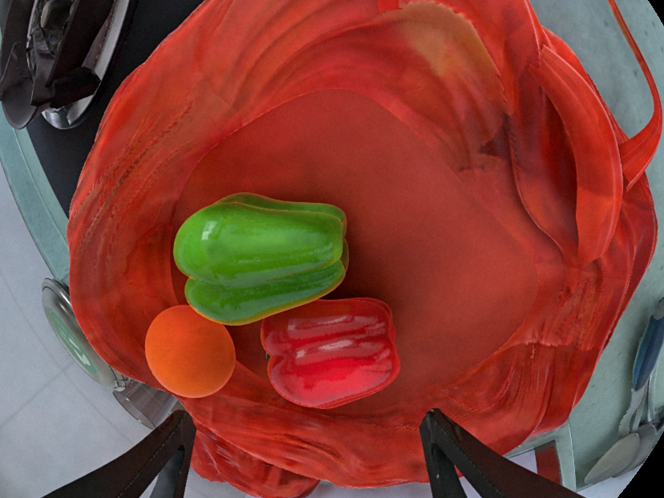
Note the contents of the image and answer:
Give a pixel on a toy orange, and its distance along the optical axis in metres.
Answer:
(177, 345), 0.171 metres

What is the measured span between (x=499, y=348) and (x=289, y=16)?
234 mm

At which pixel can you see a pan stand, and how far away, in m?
[53, 83], 0.099 m

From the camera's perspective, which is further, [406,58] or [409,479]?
[409,479]

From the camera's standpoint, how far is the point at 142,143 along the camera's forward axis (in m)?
0.12

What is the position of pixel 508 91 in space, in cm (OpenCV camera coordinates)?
(7.2, -6.0, 8.6)

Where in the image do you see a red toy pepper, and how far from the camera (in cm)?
[330,374], 14.0 cm

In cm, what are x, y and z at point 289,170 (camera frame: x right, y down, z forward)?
(-2.4, -4.4, 15.5)

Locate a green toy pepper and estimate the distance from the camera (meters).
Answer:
[244, 234], 0.108 meters

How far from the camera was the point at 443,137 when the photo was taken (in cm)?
12.6

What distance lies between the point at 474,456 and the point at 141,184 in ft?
0.68

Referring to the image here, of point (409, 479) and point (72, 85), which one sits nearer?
point (72, 85)

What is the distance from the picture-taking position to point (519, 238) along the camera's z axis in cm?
13.9

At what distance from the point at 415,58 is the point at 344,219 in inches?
3.29

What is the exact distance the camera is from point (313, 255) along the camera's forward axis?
11.6 centimetres

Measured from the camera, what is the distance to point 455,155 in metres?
0.13

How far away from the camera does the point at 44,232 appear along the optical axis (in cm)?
24.9

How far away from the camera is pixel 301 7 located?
0.09m

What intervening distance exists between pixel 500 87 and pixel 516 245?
0.298 feet

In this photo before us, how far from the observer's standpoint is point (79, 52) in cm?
10.6

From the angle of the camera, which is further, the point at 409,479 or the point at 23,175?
the point at 23,175
